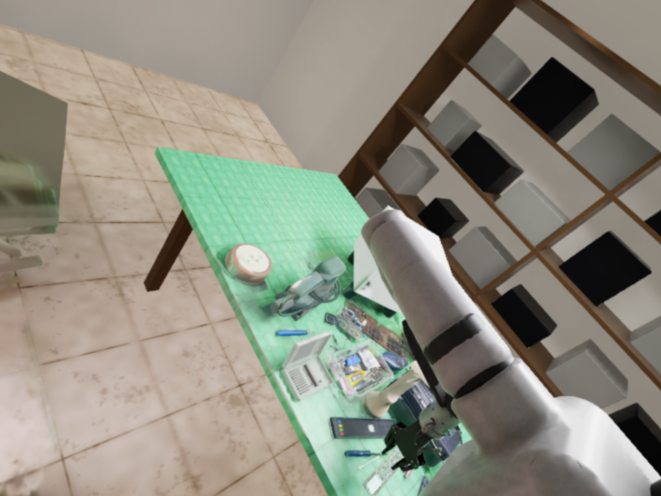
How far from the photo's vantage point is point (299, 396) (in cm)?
85.2

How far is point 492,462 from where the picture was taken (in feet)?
1.197

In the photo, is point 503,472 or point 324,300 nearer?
point 503,472

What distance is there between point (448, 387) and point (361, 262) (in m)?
0.802

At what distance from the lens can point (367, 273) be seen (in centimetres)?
113.4

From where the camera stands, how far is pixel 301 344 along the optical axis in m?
0.837

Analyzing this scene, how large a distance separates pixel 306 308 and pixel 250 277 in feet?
0.547

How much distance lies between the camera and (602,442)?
0.347 metres

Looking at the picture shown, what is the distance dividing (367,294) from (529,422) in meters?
0.797

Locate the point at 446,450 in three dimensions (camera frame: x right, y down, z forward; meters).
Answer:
(0.287, 0.506, 0.916)

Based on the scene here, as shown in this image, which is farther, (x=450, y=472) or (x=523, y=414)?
(x=450, y=472)

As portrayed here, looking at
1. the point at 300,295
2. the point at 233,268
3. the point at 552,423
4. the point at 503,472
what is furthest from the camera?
the point at 233,268

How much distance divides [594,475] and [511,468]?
6.4cm

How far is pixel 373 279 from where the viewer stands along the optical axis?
1117 millimetres

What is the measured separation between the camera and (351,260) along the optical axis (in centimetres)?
134.6

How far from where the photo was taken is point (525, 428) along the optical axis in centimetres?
36.4

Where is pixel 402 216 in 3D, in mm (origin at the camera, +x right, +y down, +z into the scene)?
(131, -54, 670)
